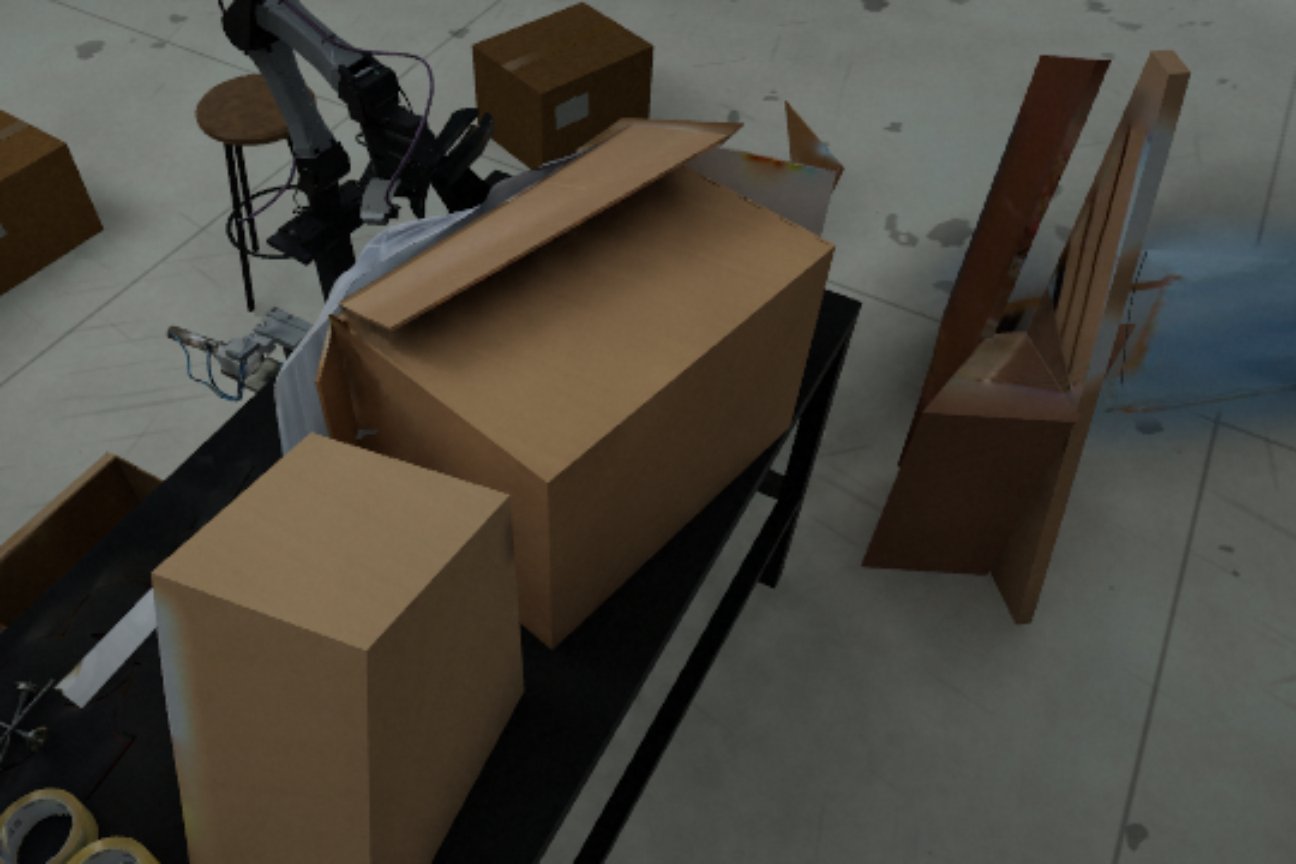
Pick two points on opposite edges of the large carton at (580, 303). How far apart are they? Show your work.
Real span ≈ 53.0 cm
Endpoints: (491, 208), (739, 472)
Apparent span = √((739 − 491)² + (472 − 208)²) = 362 px
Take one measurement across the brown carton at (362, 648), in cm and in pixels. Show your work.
Real span ≈ 40.5 cm
Endpoints: (159, 648), (520, 648)
Apparent span = 520 − 159 = 361 px
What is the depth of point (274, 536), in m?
1.03
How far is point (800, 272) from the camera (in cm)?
131.8
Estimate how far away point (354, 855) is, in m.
1.06
